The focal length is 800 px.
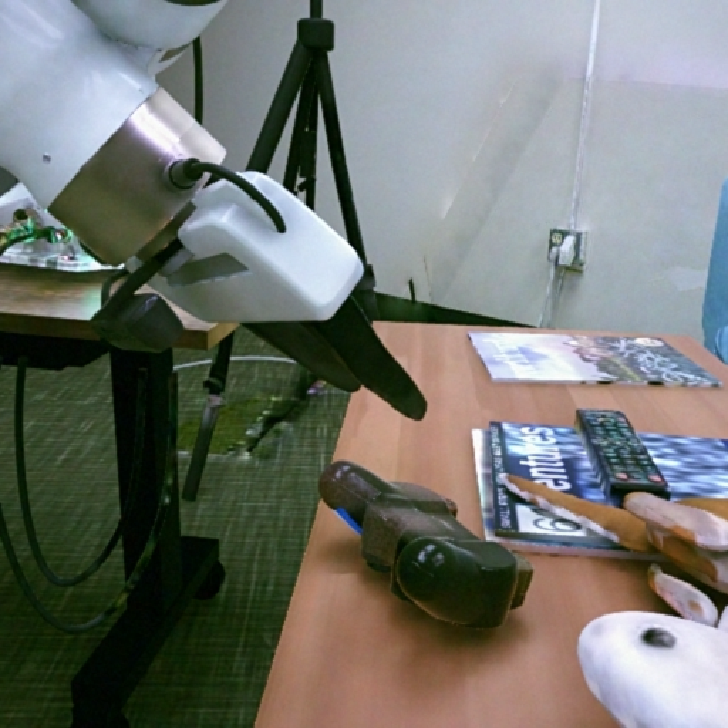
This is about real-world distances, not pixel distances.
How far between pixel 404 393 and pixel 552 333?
674mm

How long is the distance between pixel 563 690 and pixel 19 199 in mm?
763

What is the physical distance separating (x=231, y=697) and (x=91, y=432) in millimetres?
1029

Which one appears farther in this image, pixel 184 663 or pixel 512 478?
pixel 184 663

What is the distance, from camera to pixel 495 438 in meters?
0.690

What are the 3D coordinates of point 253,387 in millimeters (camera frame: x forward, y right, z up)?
(2289, -317, -67)

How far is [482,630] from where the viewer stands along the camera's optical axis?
1.466 ft

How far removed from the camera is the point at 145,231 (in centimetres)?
39.6

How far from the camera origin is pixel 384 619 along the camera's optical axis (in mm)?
454

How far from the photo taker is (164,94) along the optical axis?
0.406m

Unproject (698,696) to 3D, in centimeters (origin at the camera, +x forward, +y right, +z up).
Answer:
(30.3, 12.7, -12.6)

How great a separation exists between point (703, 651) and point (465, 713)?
121 millimetres

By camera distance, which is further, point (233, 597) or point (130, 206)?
point (233, 597)

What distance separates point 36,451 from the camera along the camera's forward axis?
71.36 inches

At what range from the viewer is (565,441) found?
0.688m

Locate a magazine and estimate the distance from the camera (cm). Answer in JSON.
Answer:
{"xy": [531, 354], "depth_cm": 97.1}

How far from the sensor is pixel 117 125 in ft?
1.248

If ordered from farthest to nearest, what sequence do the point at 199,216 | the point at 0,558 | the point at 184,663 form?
the point at 0,558, the point at 184,663, the point at 199,216
